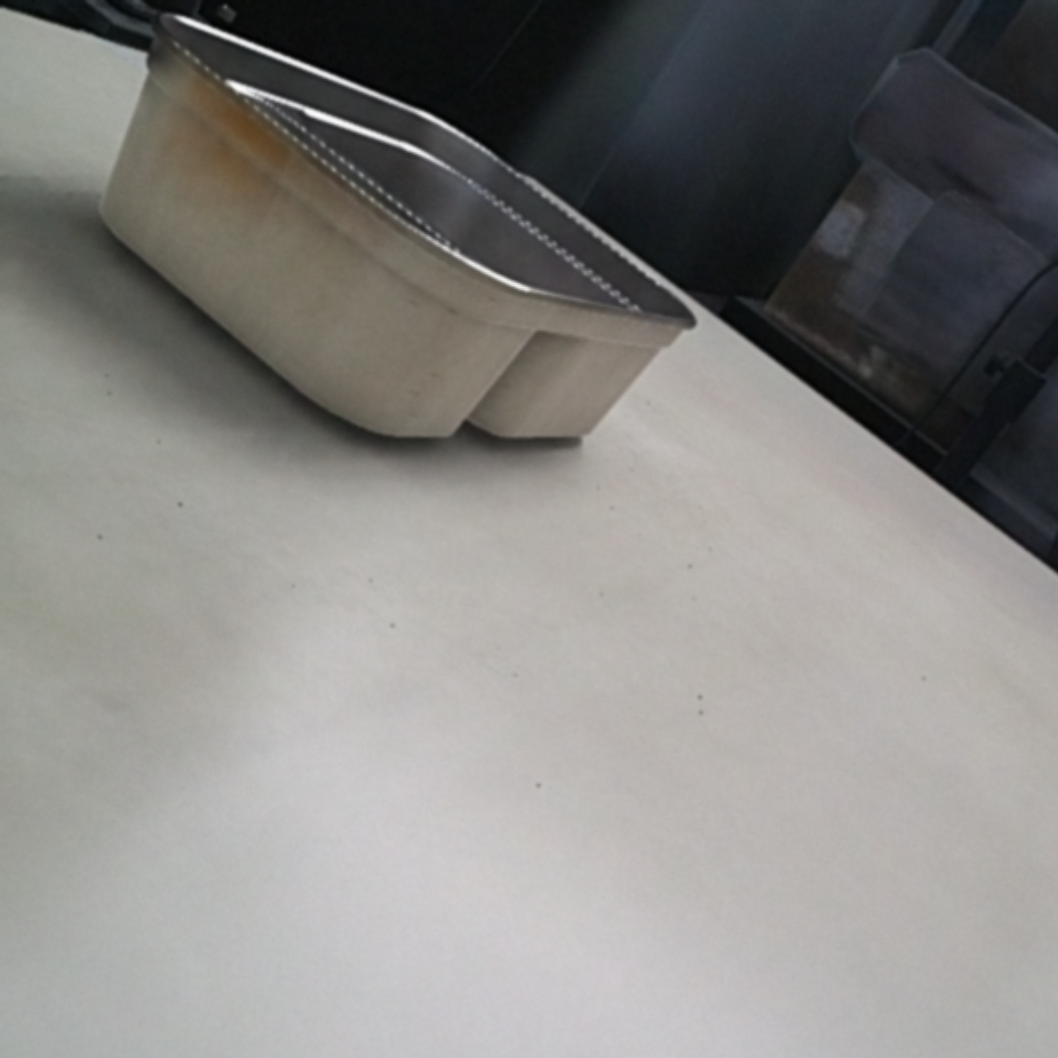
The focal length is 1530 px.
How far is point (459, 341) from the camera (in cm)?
45.4
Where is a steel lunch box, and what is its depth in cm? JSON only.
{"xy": [279, 151], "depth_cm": 43.7}
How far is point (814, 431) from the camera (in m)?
0.980
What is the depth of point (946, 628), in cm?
73.3
